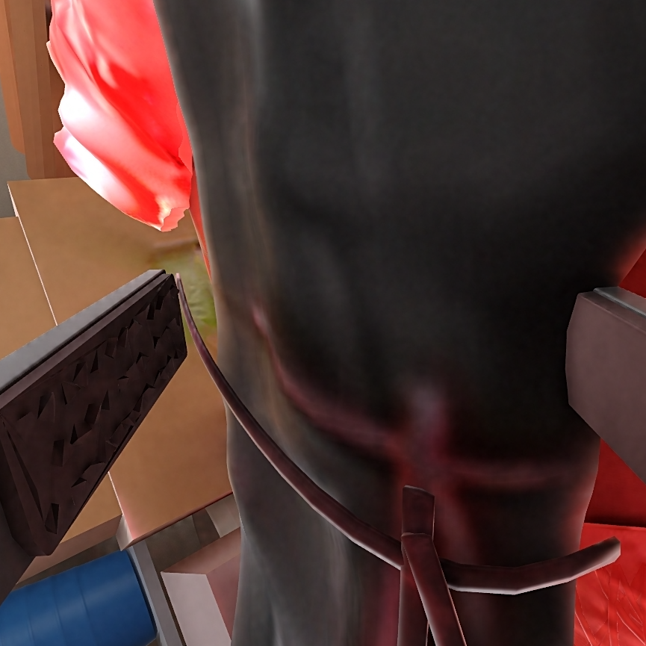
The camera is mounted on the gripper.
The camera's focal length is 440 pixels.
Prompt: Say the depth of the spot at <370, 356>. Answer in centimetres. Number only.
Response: 8.9

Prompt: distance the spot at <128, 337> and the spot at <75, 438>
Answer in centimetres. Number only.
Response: 2.0

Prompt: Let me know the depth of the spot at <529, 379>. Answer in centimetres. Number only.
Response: 7.3

